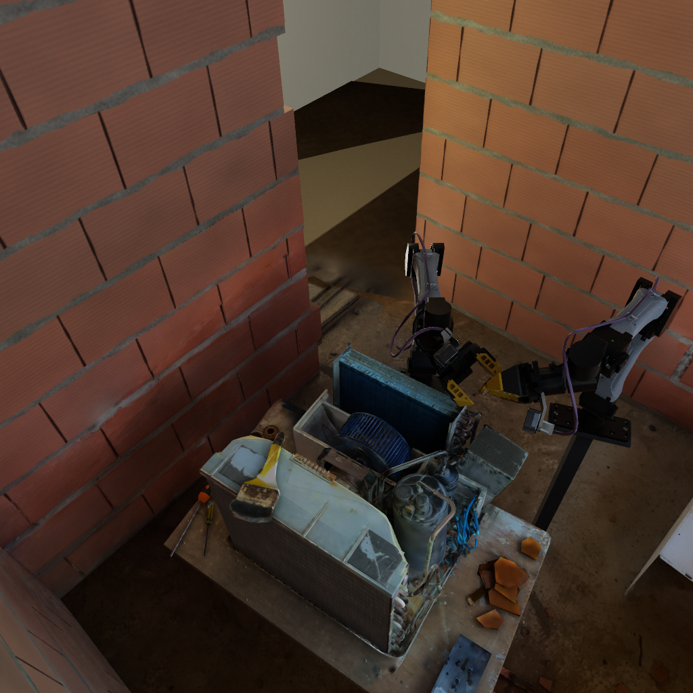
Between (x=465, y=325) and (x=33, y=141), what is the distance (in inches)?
79.49

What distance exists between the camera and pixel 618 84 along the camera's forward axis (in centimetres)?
174.5

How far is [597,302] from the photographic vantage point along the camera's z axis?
2.251 metres

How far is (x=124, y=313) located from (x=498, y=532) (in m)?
1.108

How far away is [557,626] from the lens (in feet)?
6.158

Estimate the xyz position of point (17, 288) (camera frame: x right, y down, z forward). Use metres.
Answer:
(-0.734, -0.129, 1.299)

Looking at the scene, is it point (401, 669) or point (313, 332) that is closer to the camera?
point (401, 669)

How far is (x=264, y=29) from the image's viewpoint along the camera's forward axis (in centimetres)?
145.6

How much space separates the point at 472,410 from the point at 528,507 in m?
0.460

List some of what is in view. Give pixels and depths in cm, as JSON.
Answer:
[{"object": "white appliance cover", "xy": [679, 537], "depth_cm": 171.5}, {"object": "compressor", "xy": [421, 549], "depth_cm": 119.9}, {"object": "metal bracket plate", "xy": [467, 671], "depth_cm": 114.5}, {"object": "weathered grey box", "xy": [492, 452], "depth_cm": 121.1}, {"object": "blue blower wheel", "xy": [382, 455], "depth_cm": 125.7}, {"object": "pale fan shroud", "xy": [332, 551], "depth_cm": 99.0}]

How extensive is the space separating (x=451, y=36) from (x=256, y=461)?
5.481 feet

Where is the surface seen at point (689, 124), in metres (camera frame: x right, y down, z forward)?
(0.988, -0.639, 1.676)

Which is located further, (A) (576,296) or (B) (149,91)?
(A) (576,296)

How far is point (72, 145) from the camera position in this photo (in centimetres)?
123.1

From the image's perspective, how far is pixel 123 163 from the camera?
4.404ft

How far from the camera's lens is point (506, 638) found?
1.219 m

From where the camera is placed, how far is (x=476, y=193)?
2346 mm

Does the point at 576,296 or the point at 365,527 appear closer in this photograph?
the point at 365,527
